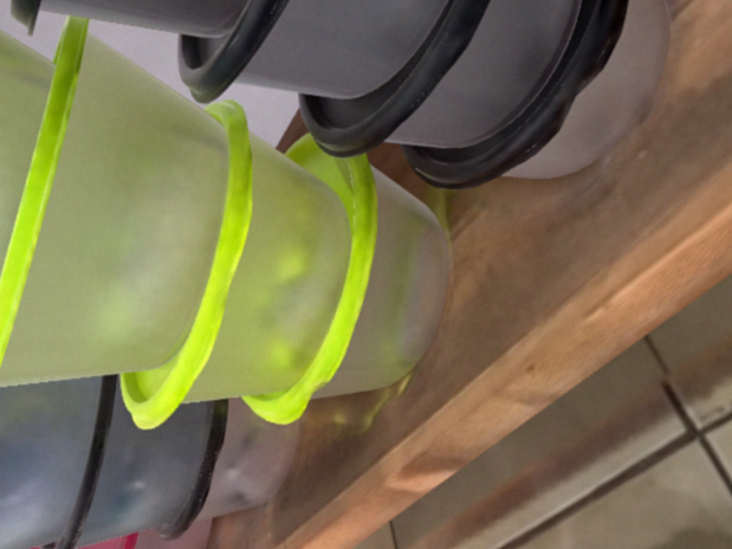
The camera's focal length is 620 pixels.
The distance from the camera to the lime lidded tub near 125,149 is 23 cm.
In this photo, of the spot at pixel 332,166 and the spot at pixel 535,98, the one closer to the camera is the spot at pixel 535,98.
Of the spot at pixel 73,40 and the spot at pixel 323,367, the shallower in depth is the spot at pixel 73,40.
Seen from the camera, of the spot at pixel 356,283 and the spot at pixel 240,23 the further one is the spot at pixel 356,283.
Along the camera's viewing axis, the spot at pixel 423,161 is 29 cm out.
